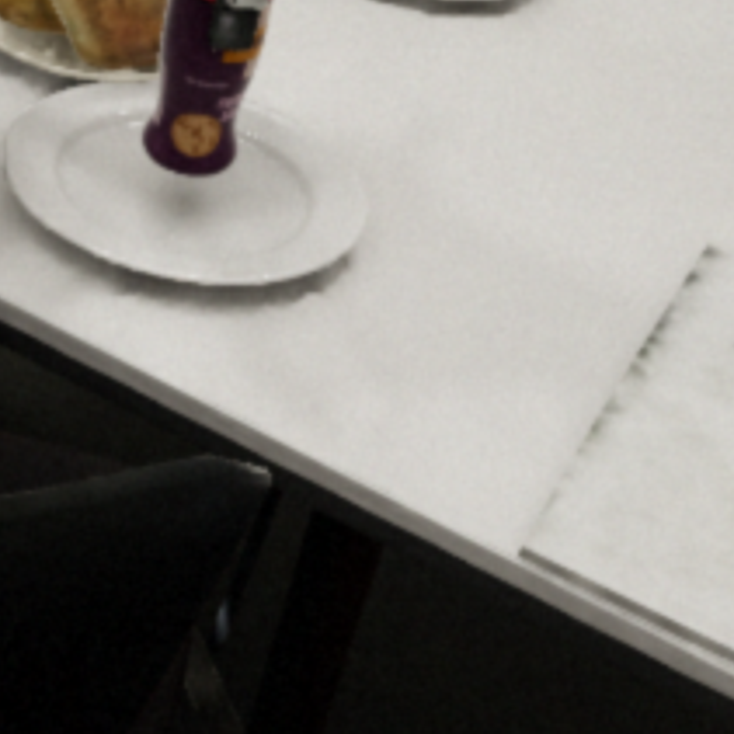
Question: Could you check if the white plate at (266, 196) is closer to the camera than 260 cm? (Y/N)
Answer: Y.

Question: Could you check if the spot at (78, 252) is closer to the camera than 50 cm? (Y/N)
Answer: N.

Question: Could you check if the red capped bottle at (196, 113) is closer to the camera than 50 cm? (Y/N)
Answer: N.

